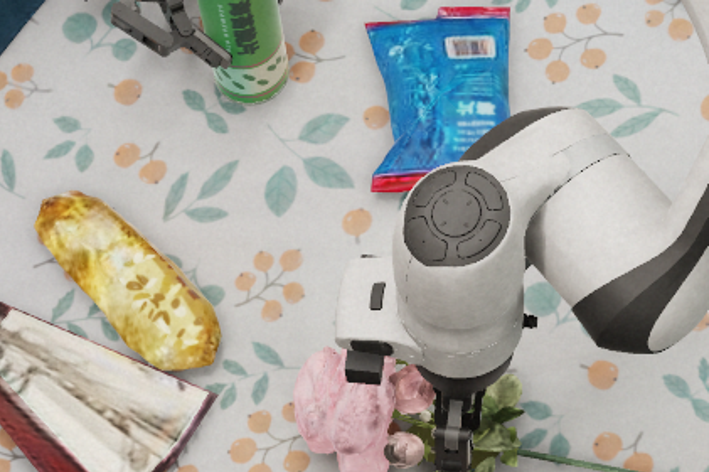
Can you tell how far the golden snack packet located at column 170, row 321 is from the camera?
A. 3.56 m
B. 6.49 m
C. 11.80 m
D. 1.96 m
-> D
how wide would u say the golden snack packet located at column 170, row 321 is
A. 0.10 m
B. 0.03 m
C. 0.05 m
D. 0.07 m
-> D
